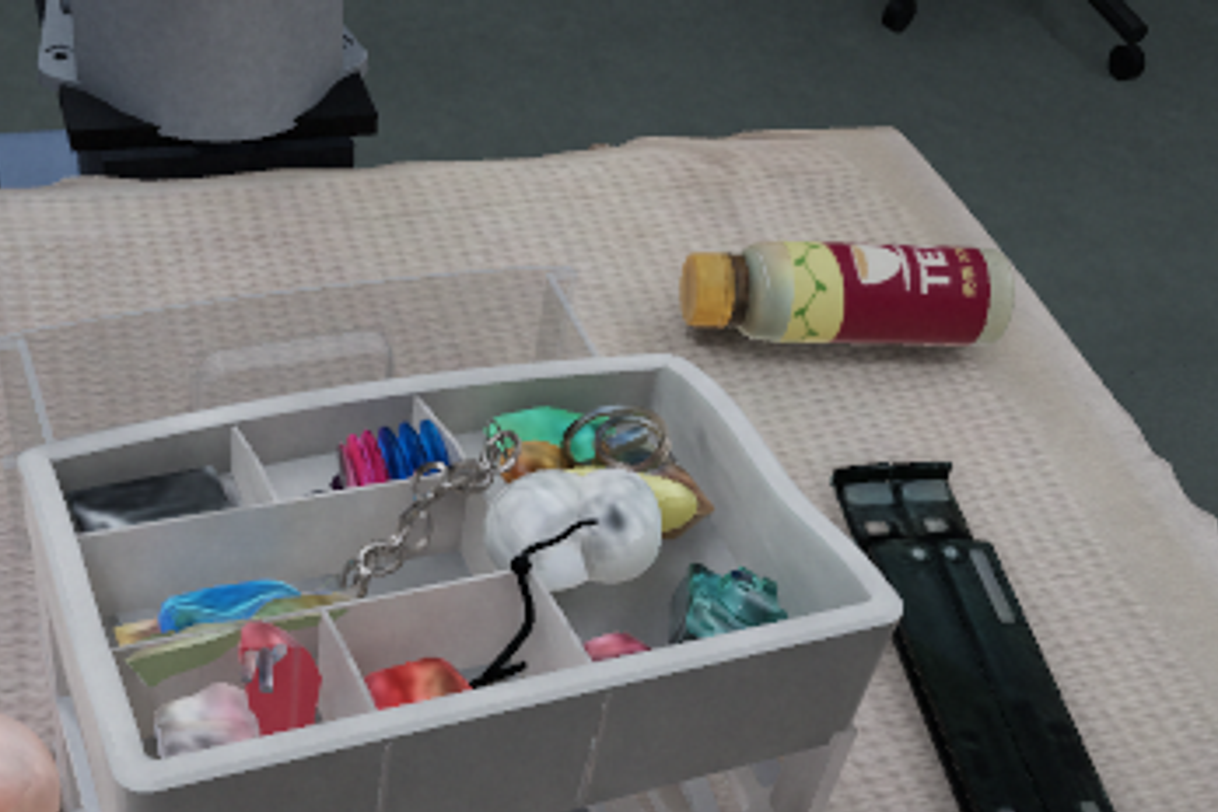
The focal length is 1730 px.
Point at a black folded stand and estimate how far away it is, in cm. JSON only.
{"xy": [1037, 803], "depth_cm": 73.1}
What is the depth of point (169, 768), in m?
0.398
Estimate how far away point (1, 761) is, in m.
0.609
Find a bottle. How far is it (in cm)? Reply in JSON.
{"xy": [848, 292], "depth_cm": 90.2}
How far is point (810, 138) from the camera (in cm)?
108.4
